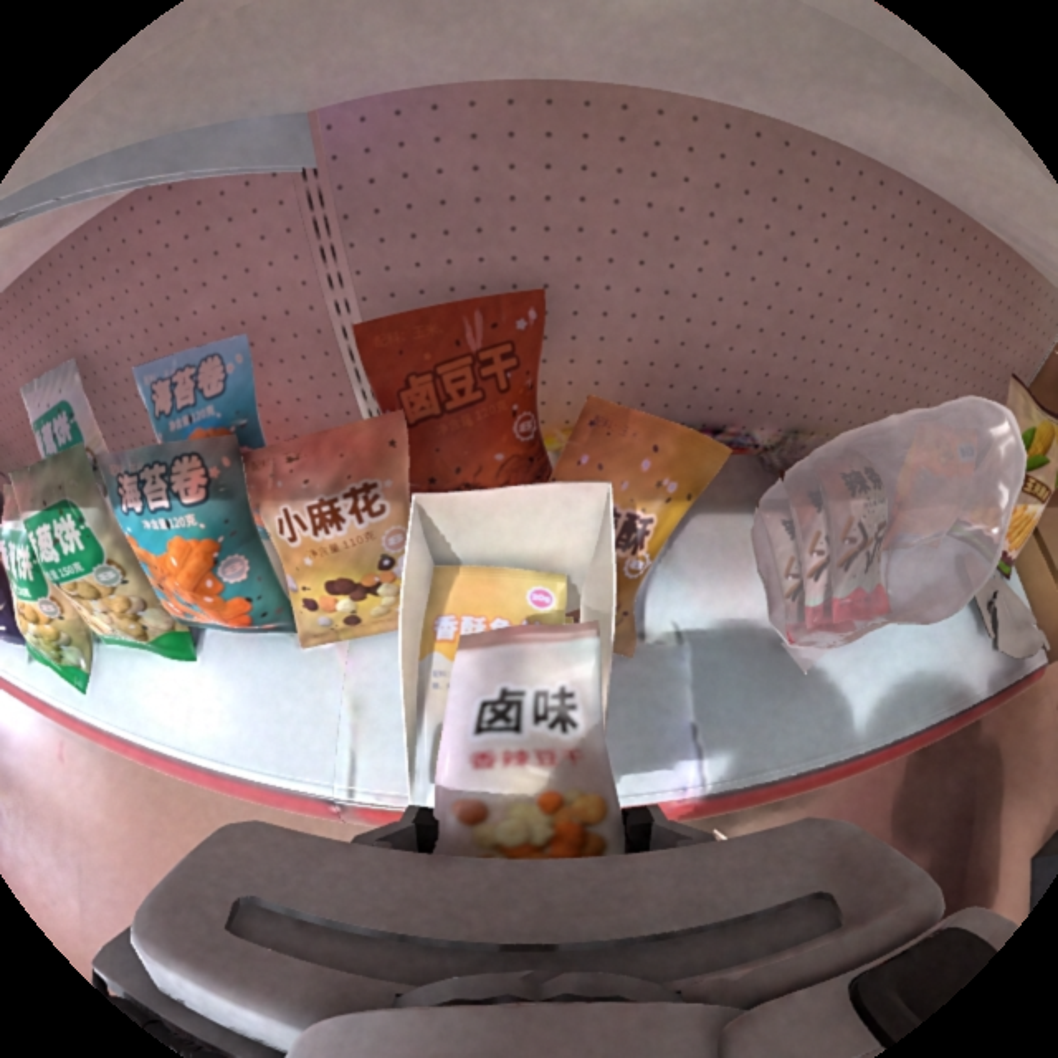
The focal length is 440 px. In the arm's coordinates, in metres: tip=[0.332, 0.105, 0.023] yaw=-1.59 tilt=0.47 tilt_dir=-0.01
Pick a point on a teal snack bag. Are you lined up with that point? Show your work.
Teal snack bag: pixel (207, 500)
Spot straight below the gripper: (532, 814)
Error right in the picture ≈ -0.214 m
Error up in the picture ≈ 0.162 m
Picture right, in the arm's axes = (cos(yaw), sin(yaw)) = (cos(-1.59), sin(-1.59)) = (-0.019, -1.000)
Picture up, in the arm's axes = (-sin(yaw), cos(yaw)) = (1.000, -0.019)
Move = error right × picture right + error up × picture up = -0.214 × (-0.019, -1.000) + 0.162 × (1.000, -0.019) = (0.166, 0.211) m
Goal = tip + move = (0.332, 0.105) + (0.166, 0.211) = (0.498, 0.316) m
Distance to move = √(0.166² + 0.211²) = 0.268 m
Lined up (within 0.02 m)? 0.268 ≥ 0.02, so no
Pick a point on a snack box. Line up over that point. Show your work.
Snack box: pixel (556, 528)
Spot straight below the gripper: (532, 814)
Error right in the picture ≈ 0.014 m
Error up in the picture ≈ 0.156 m
Picture right, in the arm's axes = (cos(yaw), sin(yaw)) = (cos(-1.59), sin(-1.59)) = (-0.019, -1.000)
Picture up, in the arm's axes = (-sin(yaw), cos(yaw)) = (1.000, -0.019)
Move = error right × picture right + error up × picture up = 0.014 × (-0.019, -1.000) + 0.156 × (1.000, -0.019) = (0.156, -0.017) m
Goal = tip + move = (0.332, 0.105) + (0.156, -0.017) = (0.488, 0.088) m
Distance to move = √(0.156² + (-0.017)²) = 0.157 m
Lined up before the move (within 0.02 m)? 0.157 ≥ 0.02, so no
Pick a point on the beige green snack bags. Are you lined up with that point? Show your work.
Beige green snack bags: pixel (116, 581)
Spot straight below the gripper: (532, 814)
Error right in the picture ≈ -0.364 m
Error up in the picture ≈ 0.123 m
Picture right, in the arm's axes = (cos(yaw), sin(yaw)) = (cos(-1.59), sin(-1.59)) = (-0.019, -1.000)
Picture up, in the arm's axes = (-sin(yaw), cos(yaw)) = (1.000, -0.019)
Move = error right × picture right + error up × picture up = -0.364 × (-0.019, -1.000) + 0.123 × (1.000, -0.019) = (0.130, 0.362) m
Goal = tip + move = (0.332, 0.105) + (0.130, 0.362) = (0.462, 0.467) m
Distance to move = √(0.130² + 0.362²) = 0.385 m
Lined up (within 0.02 m)? 0.385 ≥ 0.02, so no
